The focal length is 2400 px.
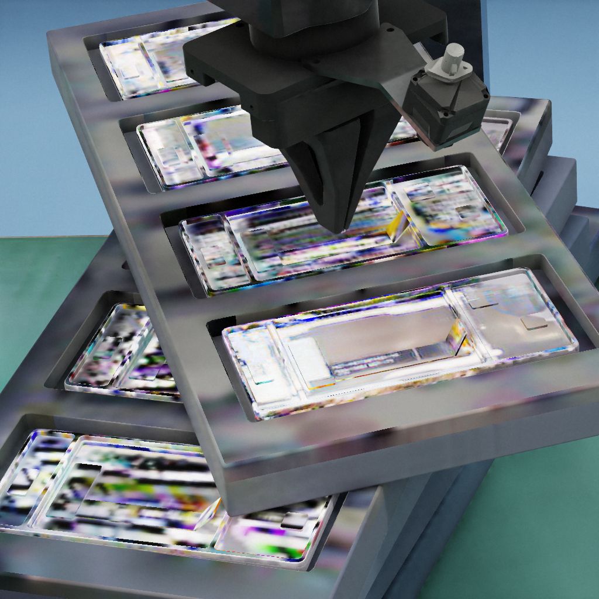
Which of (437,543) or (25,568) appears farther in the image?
(437,543)

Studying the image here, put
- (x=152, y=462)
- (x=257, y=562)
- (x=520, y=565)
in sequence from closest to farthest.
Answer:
1. (x=257, y=562)
2. (x=152, y=462)
3. (x=520, y=565)

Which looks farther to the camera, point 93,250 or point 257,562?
point 93,250

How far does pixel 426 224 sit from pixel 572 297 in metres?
0.103

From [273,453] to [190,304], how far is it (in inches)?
5.10

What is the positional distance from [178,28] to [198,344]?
0.336 m

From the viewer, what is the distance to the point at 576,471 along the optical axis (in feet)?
4.057

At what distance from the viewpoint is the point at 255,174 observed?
4.045ft

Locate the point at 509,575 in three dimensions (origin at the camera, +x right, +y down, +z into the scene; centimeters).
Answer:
(10.2, 13.5, 117.0)

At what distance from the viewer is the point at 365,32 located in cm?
103.1

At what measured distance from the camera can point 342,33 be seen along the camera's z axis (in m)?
1.023

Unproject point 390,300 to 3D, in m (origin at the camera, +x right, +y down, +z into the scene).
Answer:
(0.043, 0.000, 1.130)

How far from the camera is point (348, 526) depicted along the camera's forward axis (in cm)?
102.7

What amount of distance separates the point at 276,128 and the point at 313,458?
0.142m

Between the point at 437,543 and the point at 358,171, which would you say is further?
the point at 437,543

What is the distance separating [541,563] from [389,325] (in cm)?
15.3

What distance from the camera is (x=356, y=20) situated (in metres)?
1.024

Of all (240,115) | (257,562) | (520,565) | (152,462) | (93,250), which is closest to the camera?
(257,562)

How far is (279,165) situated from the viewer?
4.078ft

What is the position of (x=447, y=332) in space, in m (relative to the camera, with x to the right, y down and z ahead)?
(0.068, 0.015, 1.106)

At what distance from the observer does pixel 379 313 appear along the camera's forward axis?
1.124 meters

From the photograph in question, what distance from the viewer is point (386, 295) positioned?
1130 millimetres

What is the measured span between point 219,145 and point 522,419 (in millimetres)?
294
